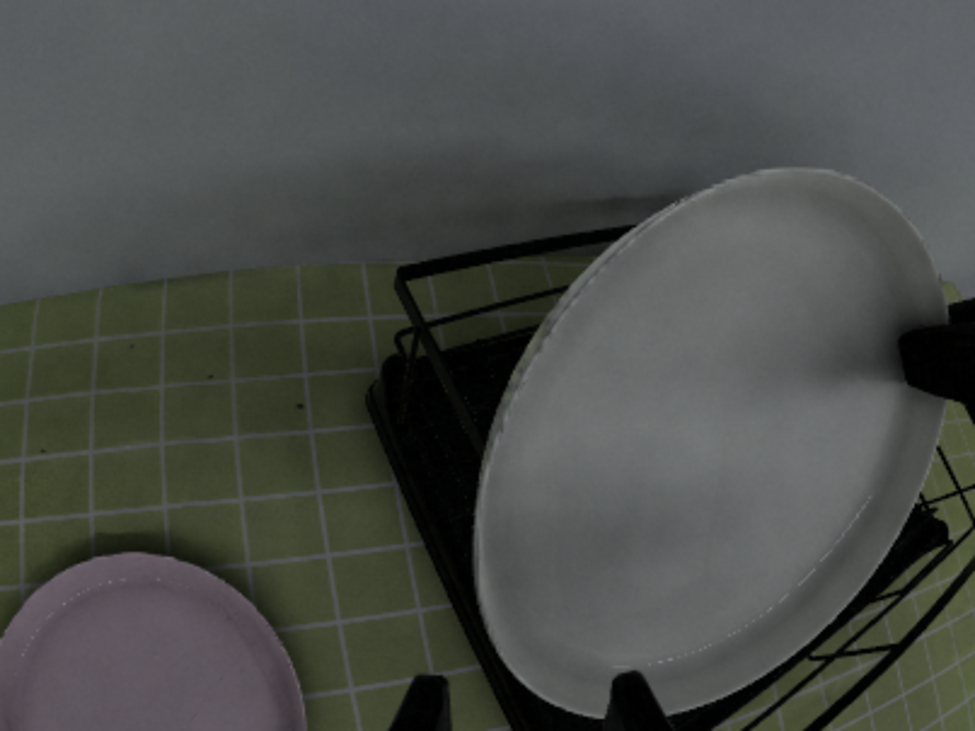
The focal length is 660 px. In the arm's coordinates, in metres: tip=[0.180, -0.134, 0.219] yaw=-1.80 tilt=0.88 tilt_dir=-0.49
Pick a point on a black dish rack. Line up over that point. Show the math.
Black dish rack: at (463, 407)
Spot straight below the gripper: (381, 705)
Error right in the image ≈ 0.015 m
Error up in the image ≈ 0.128 m
Image right, in the arm's axes = (cos(yaw), sin(yaw)) = (cos(-1.80), sin(-1.80)) = (-0.227, -0.974)
Image up, in the arm's axes = (-sin(yaw), cos(yaw)) = (0.974, -0.227)
Move = error right × image right + error up × image up = 0.015 × (-0.227, -0.974) + 0.128 × (0.974, -0.227) = (0.121, -0.044) m
New position = tip + move = (0.180, -0.134) + (0.121, -0.044) = (0.301, -0.178) m
Distance to move = √(0.121² + (-0.044)²) = 0.129 m
Lined up already (within 0.02 m)? 0.129 ≥ 0.02, so no
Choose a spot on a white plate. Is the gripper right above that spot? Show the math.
White plate: at (743, 441)
Spot straight below the gripper: (381, 705)
Error right in the image ≈ 0.081 m
Error up in the image ≈ 0.077 m
Image right, in the arm's axes = (cos(yaw), sin(yaw)) = (cos(-1.80), sin(-1.80)) = (-0.227, -0.974)
Image up, in the arm's axes = (-sin(yaw), cos(yaw)) = (0.974, -0.227)
Move = error right × image right + error up × image up = 0.081 × (-0.227, -0.974) + 0.077 × (0.974, -0.227) = (0.057, -0.096) m
New position = tip + move = (0.180, -0.134) + (0.057, -0.096) = (0.237, -0.230) m
Distance to move = √(0.057² + (-0.096)²) = 0.112 m
Lined up (within 0.02 m)? 0.112 ≥ 0.02, so no
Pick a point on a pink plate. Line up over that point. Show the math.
Pink plate: at (185, 693)
Spot straight below the gripper: (381, 705)
Error right in the image ≈ -0.110 m
Error up in the image ≈ -0.002 m
Image right, in the arm's axes = (cos(yaw), sin(yaw)) = (cos(-1.80), sin(-1.80)) = (-0.227, -0.974)
Image up, in the arm's axes = (-sin(yaw), cos(yaw)) = (0.974, -0.227)
Move = error right × image right + error up × image up = -0.110 × (-0.227, -0.974) + (-0.002) × (0.974, -0.227) = (0.023, 0.108) m
New position = tip + move = (0.180, -0.134) + (0.023, 0.108) = (0.203, -0.026) m
Distance to move = √(0.023² + 0.108²) = 0.110 m
Lined up already (within 0.02 m)? 0.110 ≥ 0.02, so no
